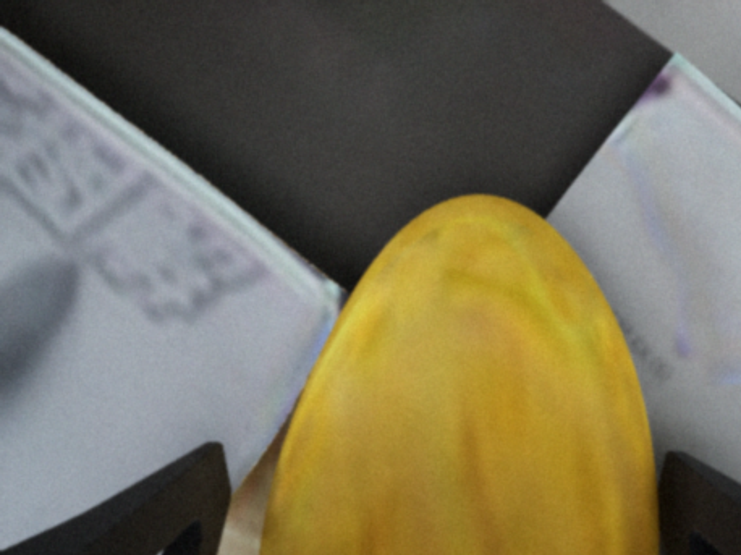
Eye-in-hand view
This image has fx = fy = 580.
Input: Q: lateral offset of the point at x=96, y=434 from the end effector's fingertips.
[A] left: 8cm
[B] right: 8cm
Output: A
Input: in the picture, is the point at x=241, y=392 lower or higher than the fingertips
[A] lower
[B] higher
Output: B
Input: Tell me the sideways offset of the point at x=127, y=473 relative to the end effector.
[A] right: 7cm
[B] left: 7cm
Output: B
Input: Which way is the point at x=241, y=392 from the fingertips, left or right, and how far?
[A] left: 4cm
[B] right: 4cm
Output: A
